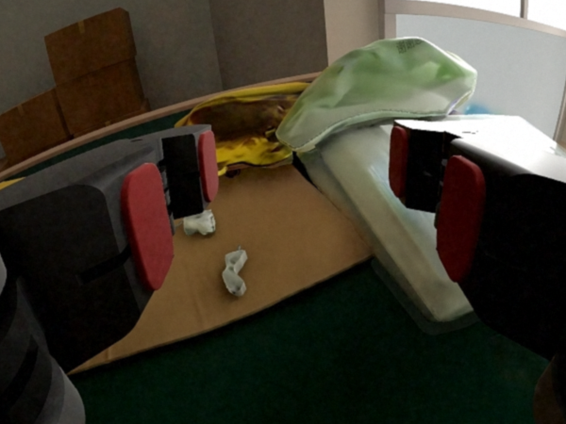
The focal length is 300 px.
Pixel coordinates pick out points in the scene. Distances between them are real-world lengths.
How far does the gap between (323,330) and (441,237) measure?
0.104 meters

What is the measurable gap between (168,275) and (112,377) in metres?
0.086

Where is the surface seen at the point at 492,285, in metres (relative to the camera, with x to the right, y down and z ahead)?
(0.050, 0.019, 0.058)

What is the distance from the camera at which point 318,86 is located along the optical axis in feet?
1.066

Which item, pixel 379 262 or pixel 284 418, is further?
pixel 379 262

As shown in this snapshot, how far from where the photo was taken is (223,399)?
5.42 inches

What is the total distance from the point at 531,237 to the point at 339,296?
0.474 ft

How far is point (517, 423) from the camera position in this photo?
91 millimetres

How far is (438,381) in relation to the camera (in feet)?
0.411

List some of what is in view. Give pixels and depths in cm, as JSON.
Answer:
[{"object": "green white plastic bag", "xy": [440, 75], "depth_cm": 33.5}]

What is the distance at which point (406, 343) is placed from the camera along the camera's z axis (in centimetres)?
14.8

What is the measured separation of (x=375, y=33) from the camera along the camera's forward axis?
754 mm

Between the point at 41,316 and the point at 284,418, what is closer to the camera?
the point at 41,316

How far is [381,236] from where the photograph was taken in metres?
0.194

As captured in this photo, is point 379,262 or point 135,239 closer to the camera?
point 135,239

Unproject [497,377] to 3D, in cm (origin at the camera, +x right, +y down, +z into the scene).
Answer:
(11.2, 9.3, 11.5)

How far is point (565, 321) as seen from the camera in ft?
0.135

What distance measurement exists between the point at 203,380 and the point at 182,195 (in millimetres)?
103
